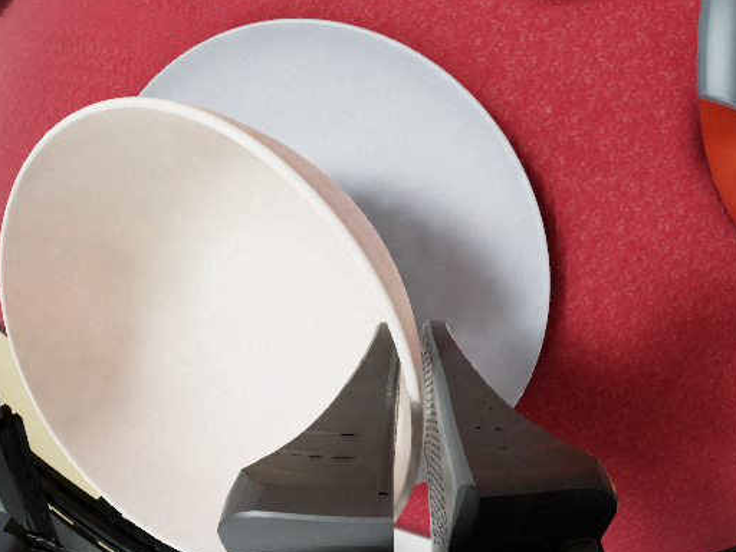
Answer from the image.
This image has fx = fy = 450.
Tell me how far into the scene the spot at (155, 61) sits, measured from the camera.
A. 197 millimeters
B. 379 millimeters
C. 102 millimeters
-> A.
The spot at (559, 324) vs the spot at (143, 544), which is nearer the lens?
A. the spot at (559, 324)
B. the spot at (143, 544)
-> A.
Assess if the spot at (627, 408) is at a larger distance from the camera than the spot at (71, 311).
A. Yes
B. No
-> A.
What is the distance between the camera and the spot at (174, 42)?
A. 279 millimeters
B. 408 millimeters
C. 192 millimeters
D. 595 millimeters
-> C.
Can you tell how far the spot at (258, 115) is from the camera?
A. 178 millimeters
B. 386 millimeters
C. 82 millimeters
D. 837 millimeters
-> A.
